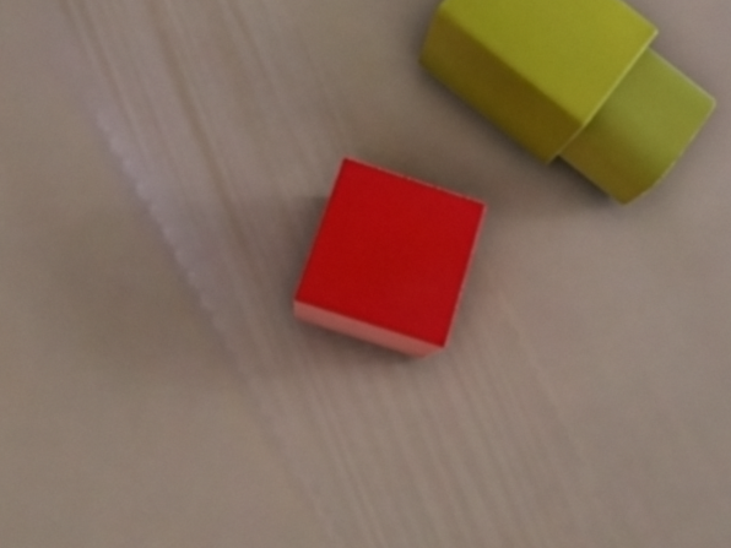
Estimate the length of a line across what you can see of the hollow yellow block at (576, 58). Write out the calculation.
Actual span ≈ 4.1 cm
Endpoints: (513, 139), (622, 1)
Span in pixels = √((622 − 513)² + (139 − 1)²) = 176 px
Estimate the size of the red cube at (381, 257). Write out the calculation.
Actual span ≈ 3.0 cm
Endpoints: (316, 236), (463, 285)
Span in pixels = √((463 − 316)² + (285 − 236)²) = 155 px
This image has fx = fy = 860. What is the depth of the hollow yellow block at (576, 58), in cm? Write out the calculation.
Distance = focal length × actual span ÷ span in pixels = 860 × 4.1 ÷ 176 = 20.0 cm
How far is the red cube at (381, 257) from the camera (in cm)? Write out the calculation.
Distance = focal length × actual span ÷ span in pixels = 860 × 3.0 ÷ 155 = 16.6 cm
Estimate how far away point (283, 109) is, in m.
0.21
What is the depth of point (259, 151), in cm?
20.2
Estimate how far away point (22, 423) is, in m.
0.18
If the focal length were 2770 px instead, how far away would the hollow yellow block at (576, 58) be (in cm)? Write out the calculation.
Distance = focal length × actual span ÷ span in pixels = 2770 × 4.1 ÷ 176 = 64.5 cm
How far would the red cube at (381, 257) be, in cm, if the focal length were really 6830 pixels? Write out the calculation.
Distance = focal length × actual span ÷ span in pixels = 6830 × 3.0 ÷ 155 = 132.2 cm
